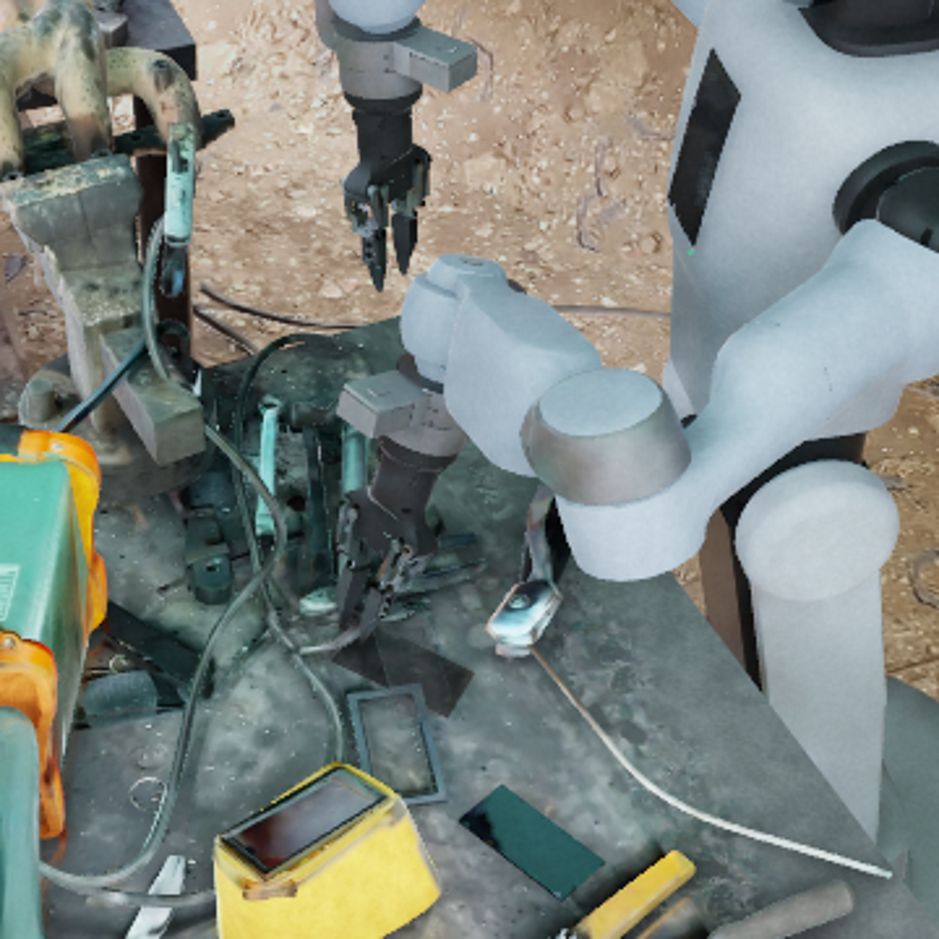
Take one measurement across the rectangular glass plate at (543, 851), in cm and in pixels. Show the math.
Real size ≈ 10.8 cm
Edges: (480, 802), (584, 882)
Size in pixels = √((584 - 480)² + (882 - 802)²) = 131 px
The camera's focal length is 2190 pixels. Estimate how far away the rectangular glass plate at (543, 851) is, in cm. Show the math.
Depth = focal length · real size / size in pixels = 2190 · 10.8 / 131 = 180.5 cm
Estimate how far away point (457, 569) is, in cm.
191.1
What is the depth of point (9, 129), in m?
1.945
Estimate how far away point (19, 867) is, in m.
1.574
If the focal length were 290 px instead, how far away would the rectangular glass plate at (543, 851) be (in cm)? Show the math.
Depth = focal length · real size / size in pixels = 290 · 10.8 / 131 = 23.9 cm
